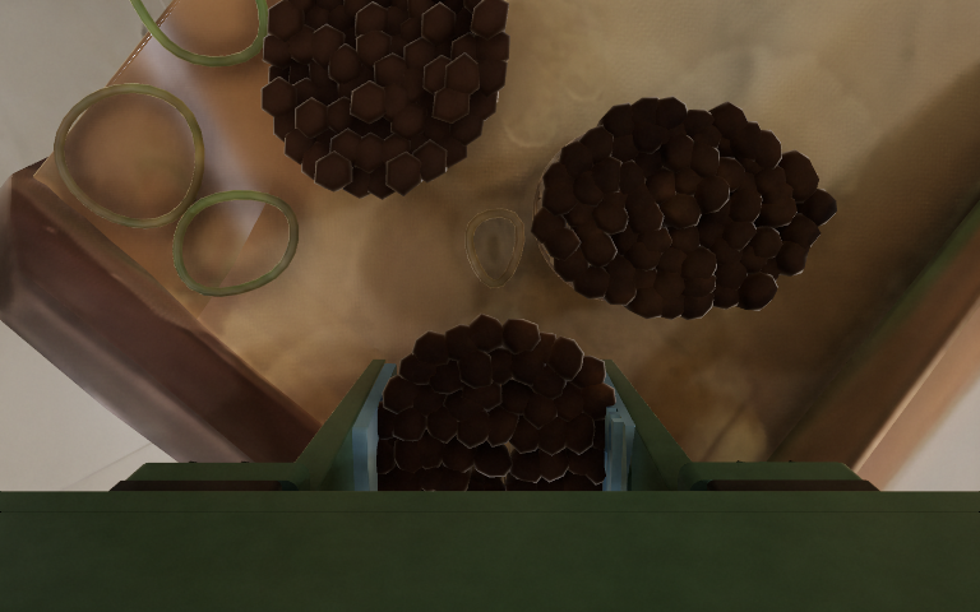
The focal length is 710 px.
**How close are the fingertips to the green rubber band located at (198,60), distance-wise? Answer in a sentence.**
The green rubber band located at (198,60) lies roughly 12.6 cm from the fingertips.

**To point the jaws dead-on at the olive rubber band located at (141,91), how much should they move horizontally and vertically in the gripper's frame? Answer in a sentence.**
Aligning the claw with the olive rubber band located at (141,91) in the gripper frame takes 10.0 cm left and 8.2 cm up.

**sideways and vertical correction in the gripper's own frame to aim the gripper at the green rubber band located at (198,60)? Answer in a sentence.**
To center the green rubber band located at (198,60) on the tool axis, the gripper moves 8.3 cm left and 9.0 cm up.

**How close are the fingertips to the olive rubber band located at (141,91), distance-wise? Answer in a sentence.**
The olive rubber band located at (141,91) lies roughly 13.3 cm from the fingertips.

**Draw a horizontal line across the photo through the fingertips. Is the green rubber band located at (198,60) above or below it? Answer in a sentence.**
In the photo, the green rubber band located at (198,60) is above the fingertips.

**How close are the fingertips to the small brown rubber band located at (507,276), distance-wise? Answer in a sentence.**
The small brown rubber band located at (507,276) lies roughly 4.4 cm from the fingertips.

